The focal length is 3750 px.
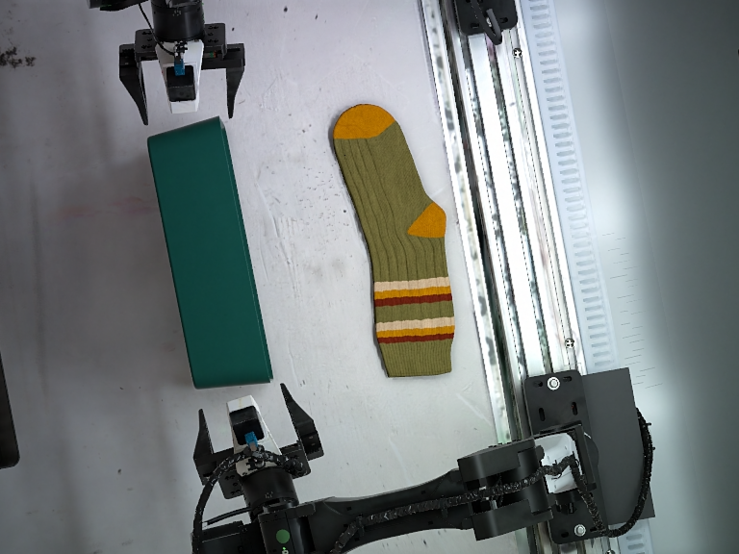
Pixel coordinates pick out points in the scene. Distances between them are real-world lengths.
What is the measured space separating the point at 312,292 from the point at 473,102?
0.30 metres

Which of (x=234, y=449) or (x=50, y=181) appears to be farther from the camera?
(x=50, y=181)

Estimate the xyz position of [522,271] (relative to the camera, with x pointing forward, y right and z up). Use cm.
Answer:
(445.1, 18.2, 0.6)

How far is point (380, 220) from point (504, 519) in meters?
0.56

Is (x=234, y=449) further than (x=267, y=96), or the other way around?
(x=267, y=96)

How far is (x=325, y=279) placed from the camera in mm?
4432

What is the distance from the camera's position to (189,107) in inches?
162.46

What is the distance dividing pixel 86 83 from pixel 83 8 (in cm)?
8.9

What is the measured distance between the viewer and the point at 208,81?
14.527ft

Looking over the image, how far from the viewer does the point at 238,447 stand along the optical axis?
4.11m

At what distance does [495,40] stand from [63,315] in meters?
0.60

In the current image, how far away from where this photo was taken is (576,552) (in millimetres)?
4444

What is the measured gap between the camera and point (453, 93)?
447.3 cm

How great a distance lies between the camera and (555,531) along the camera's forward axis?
4.42m

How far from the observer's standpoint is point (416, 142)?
14.586 feet

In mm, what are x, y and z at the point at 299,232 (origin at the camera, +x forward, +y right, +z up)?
(4431, -82, 53)
